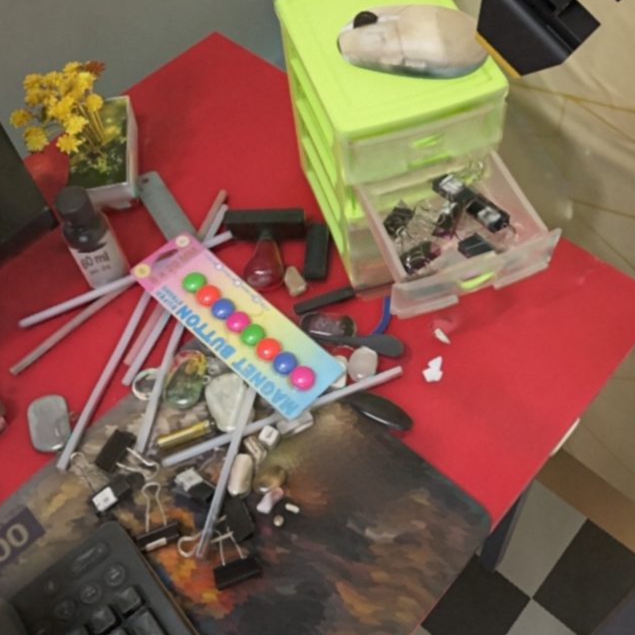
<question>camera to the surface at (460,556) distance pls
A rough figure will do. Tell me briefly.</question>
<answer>Somewhere near 24 inches.</answer>
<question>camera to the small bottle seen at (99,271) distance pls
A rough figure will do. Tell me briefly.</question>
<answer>29 inches from the camera.</answer>
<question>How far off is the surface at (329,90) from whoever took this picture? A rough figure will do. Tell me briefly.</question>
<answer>About 23 inches.</answer>
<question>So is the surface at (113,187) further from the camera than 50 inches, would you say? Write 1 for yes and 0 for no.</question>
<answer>0</answer>
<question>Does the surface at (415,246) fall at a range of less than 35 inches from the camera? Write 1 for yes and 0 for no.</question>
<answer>1</answer>
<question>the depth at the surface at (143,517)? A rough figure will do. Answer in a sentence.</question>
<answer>Its depth is about 25 inches.</answer>
